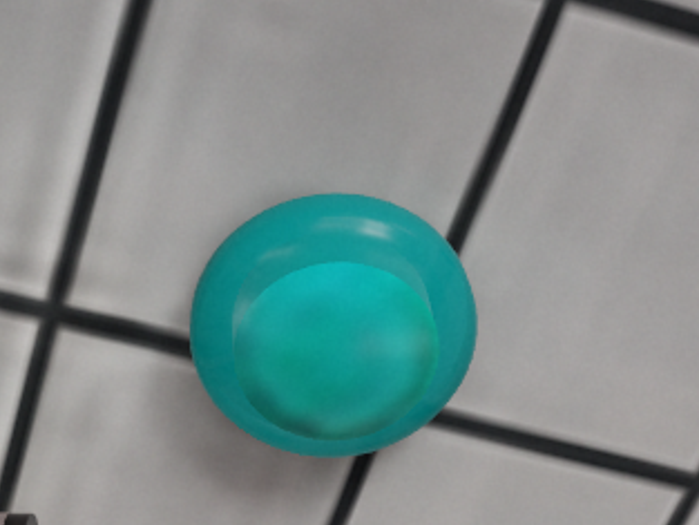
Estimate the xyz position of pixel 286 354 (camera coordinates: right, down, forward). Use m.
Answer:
(-0.006, 0.009, 0.140)

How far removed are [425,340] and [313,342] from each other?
11 mm

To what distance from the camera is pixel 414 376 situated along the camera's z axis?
14.3 centimetres

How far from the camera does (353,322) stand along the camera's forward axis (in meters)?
0.139

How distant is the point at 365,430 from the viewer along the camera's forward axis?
0.146 meters

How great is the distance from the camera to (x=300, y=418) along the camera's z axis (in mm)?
144

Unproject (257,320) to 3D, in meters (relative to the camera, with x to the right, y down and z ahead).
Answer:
(-0.009, 0.006, 0.139)

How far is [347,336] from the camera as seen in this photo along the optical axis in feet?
0.457

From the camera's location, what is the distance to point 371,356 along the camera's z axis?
141 mm

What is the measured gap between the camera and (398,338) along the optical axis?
140 mm

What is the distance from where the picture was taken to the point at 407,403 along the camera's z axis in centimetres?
14.5
